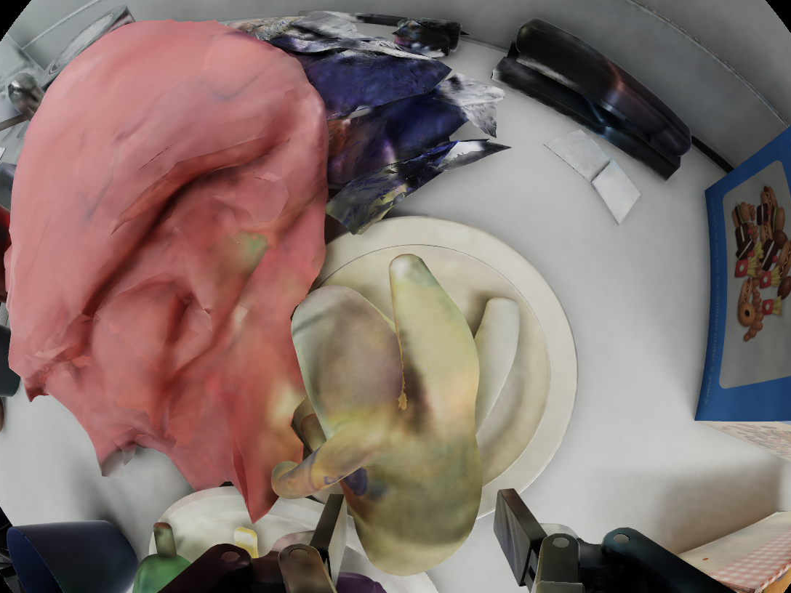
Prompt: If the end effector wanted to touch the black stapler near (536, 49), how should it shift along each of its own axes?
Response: Shift 89 mm to the right, 271 mm up and 41 mm forward.

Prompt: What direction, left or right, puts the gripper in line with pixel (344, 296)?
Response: Left!

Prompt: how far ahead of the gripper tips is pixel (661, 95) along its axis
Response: 52 mm or so.

